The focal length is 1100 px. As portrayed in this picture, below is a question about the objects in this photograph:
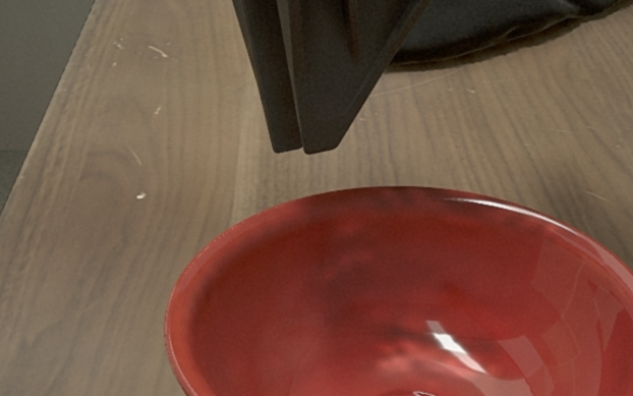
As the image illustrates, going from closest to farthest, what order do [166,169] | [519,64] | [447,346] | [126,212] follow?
[447,346] < [126,212] < [166,169] < [519,64]

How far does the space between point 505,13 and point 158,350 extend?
34.9cm

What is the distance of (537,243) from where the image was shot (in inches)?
16.21

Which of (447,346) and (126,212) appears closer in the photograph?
(447,346)

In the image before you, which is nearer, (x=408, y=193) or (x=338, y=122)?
(x=338, y=122)

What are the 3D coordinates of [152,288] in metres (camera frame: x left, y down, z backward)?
(0.070, 0.038, -0.469)

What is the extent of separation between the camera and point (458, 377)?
16.11 inches

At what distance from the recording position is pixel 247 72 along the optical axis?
0.66m

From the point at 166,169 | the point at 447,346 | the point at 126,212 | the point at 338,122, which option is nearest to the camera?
the point at 338,122

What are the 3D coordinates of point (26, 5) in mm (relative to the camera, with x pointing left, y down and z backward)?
(587, -390, -2244)

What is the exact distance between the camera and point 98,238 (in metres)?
0.50

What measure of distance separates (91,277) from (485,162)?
0.691 ft

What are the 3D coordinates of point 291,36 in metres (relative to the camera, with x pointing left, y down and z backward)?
(0.009, -0.056, -0.380)

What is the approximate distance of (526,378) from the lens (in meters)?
0.40

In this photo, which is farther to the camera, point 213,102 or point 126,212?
point 213,102

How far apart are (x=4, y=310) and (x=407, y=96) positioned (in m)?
0.27

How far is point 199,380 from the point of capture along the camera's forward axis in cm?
33.5

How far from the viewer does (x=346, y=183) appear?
0.55 meters

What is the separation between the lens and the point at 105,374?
0.42m

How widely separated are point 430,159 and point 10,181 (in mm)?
1859

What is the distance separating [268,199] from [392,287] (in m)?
0.12

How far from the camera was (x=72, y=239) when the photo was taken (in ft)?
1.65

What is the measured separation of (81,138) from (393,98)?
0.18 m
